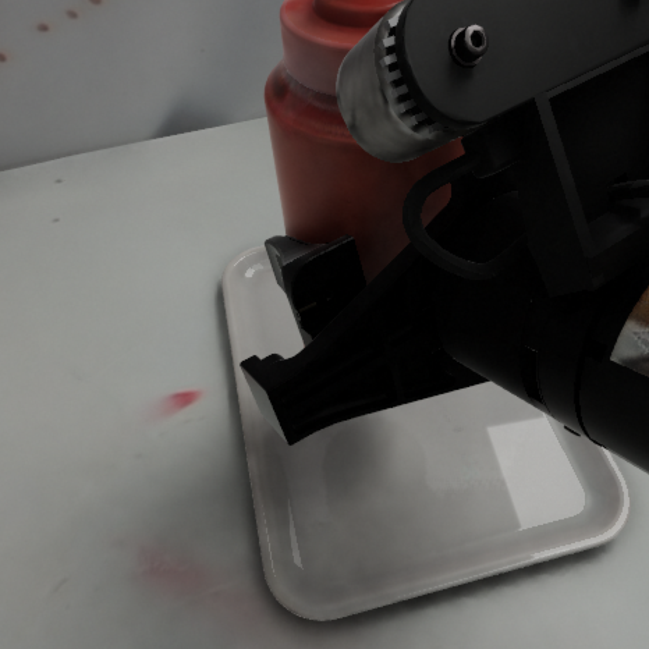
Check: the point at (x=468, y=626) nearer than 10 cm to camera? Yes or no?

no

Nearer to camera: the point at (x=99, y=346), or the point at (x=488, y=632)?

the point at (x=488, y=632)

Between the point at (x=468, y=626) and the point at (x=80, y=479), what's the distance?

22.5 cm

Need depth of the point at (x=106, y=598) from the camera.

30.4 cm

